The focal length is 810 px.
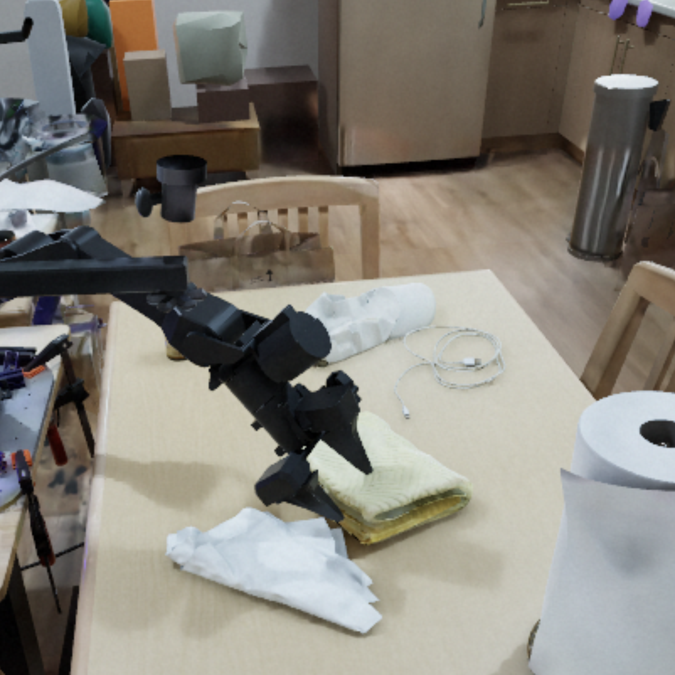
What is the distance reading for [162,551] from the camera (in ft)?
3.180

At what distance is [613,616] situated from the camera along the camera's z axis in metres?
0.726

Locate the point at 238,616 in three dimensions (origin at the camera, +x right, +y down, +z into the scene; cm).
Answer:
(-11.1, 31.4, 88.1)

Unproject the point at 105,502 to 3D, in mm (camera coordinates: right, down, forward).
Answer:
(-310, 220, 1047)

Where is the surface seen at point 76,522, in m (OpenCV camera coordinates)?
(-0.708, 0.502, 2.113)

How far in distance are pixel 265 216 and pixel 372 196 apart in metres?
0.270

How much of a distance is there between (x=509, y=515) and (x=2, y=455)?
68.4 cm

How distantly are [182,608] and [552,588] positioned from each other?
40.0 cm

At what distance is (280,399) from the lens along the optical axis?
2.954 ft

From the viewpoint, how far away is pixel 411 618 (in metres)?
0.887

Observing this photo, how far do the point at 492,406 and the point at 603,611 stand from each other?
0.546 meters

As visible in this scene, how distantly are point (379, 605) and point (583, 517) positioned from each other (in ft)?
0.976

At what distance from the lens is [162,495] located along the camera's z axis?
3.484 feet

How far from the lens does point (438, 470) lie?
1.038 m

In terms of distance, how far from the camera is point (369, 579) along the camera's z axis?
0.917m

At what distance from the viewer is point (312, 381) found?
1.319 meters

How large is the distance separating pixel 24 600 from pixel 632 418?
93.0 centimetres

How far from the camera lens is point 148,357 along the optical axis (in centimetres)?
138.1
